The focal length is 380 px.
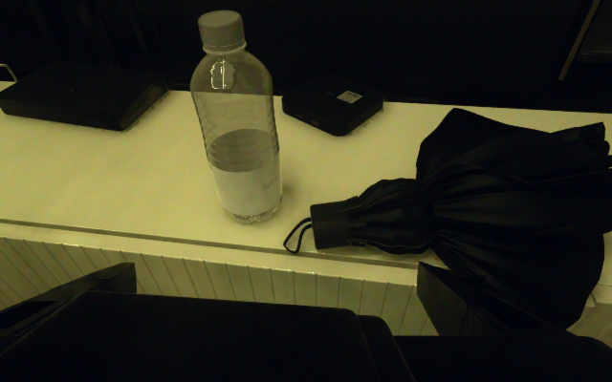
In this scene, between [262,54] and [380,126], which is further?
[262,54]

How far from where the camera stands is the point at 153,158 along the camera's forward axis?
46.7 cm

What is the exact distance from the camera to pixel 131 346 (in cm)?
2.5

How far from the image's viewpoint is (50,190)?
0.428m

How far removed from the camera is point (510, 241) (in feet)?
1.049

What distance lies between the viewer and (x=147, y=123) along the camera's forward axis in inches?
20.67

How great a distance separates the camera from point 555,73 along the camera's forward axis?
529mm

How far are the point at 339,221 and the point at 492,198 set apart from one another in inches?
5.01

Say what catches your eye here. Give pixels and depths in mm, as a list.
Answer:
- black umbrella [526, 226]: 299 mm
- black flat box [45, 95]: 529 mm
- clear plastic bottle [247, 195]: 345 mm

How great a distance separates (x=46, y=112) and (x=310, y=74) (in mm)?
381

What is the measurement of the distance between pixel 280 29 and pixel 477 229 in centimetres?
40.0

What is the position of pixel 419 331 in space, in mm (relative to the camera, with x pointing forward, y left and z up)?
(375, -113, -141)

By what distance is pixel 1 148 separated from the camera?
49.1cm

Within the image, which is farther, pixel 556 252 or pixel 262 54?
pixel 262 54

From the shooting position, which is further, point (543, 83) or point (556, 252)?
point (543, 83)

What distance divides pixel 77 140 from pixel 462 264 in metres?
0.489

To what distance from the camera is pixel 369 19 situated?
521 mm

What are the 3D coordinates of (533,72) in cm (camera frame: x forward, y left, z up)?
(53.4, -32.4, 17.0)
